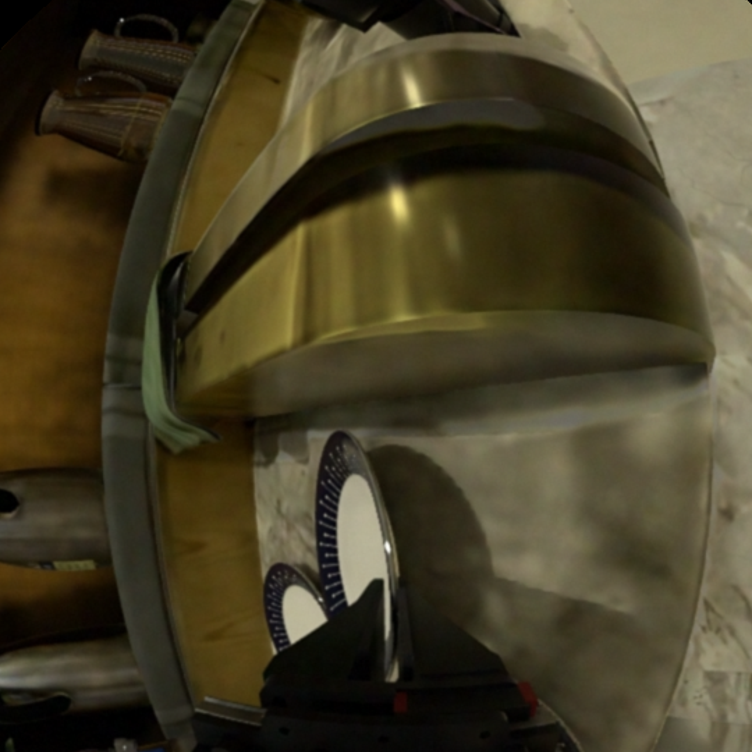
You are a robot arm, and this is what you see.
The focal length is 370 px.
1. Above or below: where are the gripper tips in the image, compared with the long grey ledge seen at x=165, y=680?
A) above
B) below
A) above
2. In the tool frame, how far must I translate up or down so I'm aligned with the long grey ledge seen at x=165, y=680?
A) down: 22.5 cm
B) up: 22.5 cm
A) down: 22.5 cm
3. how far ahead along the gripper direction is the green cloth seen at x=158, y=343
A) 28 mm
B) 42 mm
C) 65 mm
C) 65 mm
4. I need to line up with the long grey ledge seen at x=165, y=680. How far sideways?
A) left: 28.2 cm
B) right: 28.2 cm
A) left: 28.2 cm
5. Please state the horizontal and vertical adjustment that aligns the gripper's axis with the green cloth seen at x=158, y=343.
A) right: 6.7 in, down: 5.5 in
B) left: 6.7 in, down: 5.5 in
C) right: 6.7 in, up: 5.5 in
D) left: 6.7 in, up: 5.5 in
D) left: 6.7 in, up: 5.5 in
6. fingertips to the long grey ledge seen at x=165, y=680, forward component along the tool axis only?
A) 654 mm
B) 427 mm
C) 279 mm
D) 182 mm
D) 182 mm
